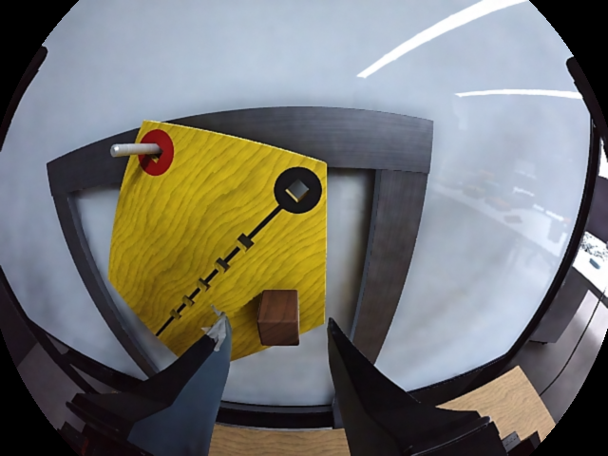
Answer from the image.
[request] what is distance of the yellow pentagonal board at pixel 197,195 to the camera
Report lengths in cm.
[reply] That's 9.8 cm.
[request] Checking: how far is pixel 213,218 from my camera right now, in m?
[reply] It's about 0.102 m away.
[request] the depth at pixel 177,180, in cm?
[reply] Around 9.5 cm.
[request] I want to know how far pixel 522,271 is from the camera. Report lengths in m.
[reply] 0.161 m or so.
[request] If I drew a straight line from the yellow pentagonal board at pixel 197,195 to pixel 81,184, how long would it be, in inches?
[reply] Approximately 4.3 in.
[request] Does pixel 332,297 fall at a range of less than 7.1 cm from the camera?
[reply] no
